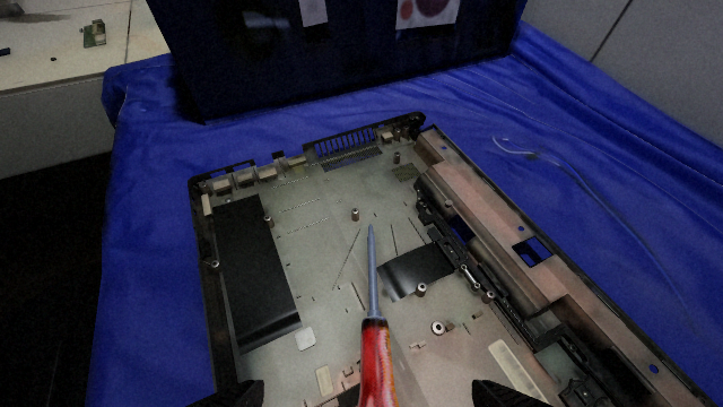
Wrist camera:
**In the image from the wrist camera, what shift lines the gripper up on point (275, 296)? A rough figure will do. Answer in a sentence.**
It needs 0.06 metres left and 0.01 metres up.

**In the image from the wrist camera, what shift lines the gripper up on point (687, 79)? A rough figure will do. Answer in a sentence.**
It needs 0.34 metres right and 0.19 metres up.

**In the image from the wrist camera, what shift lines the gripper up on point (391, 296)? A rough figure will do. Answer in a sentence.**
It needs 0.02 metres right and 0.00 metres up.

